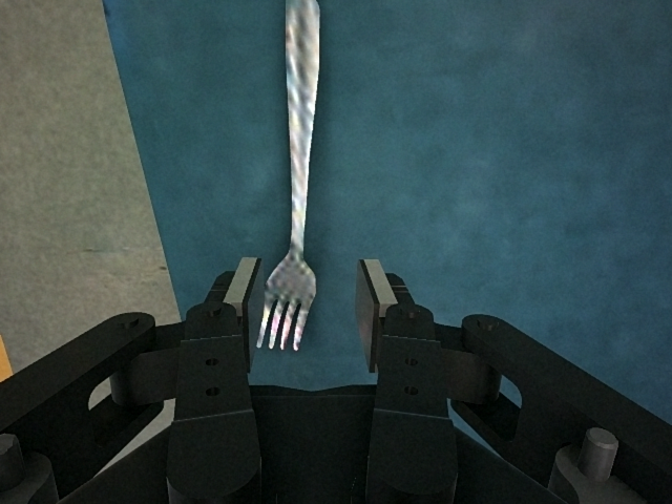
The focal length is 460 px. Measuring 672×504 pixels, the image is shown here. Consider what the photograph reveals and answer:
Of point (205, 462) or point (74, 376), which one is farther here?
point (74, 376)

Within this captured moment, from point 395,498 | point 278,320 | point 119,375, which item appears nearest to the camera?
point 395,498

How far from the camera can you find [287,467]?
0.07 m

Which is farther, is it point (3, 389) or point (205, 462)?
point (3, 389)

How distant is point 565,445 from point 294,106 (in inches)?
6.64

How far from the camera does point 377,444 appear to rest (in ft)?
0.21

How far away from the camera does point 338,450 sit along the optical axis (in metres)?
0.07

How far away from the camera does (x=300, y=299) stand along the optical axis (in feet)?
0.81

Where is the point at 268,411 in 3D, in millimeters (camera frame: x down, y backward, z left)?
(29, -83, 12)

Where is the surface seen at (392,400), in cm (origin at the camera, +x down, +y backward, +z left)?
(2.5, -7.8, -0.9)

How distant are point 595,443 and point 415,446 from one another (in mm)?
35

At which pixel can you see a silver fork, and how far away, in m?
(303, 23), 0.199 m

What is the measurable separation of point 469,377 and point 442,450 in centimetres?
5.3

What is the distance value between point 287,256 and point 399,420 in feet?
0.54

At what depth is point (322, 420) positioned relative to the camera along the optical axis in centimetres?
8.1

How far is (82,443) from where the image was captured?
92mm

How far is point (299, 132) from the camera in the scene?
0.692ft

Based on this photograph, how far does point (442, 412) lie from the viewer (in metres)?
0.07
